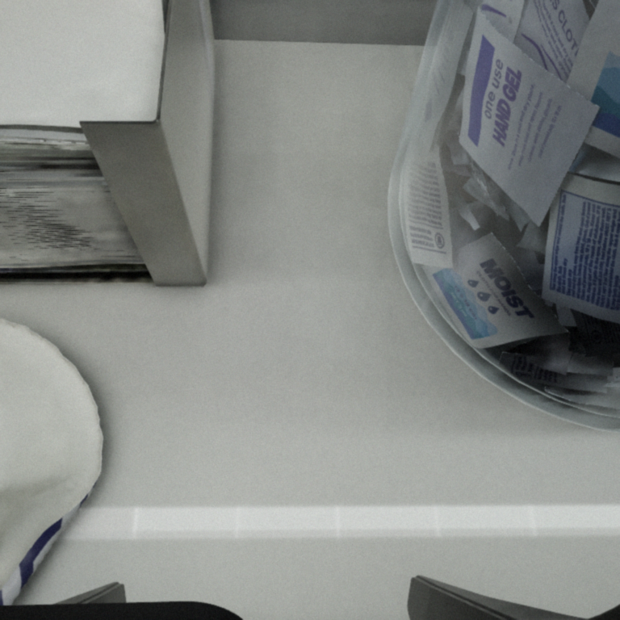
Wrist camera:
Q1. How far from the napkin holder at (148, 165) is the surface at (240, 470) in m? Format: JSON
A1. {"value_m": 0.129}

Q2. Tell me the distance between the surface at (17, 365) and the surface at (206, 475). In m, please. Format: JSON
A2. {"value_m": 0.092}

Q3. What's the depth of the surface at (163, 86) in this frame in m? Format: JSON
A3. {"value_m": 0.181}

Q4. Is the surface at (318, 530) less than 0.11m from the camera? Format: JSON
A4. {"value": false}

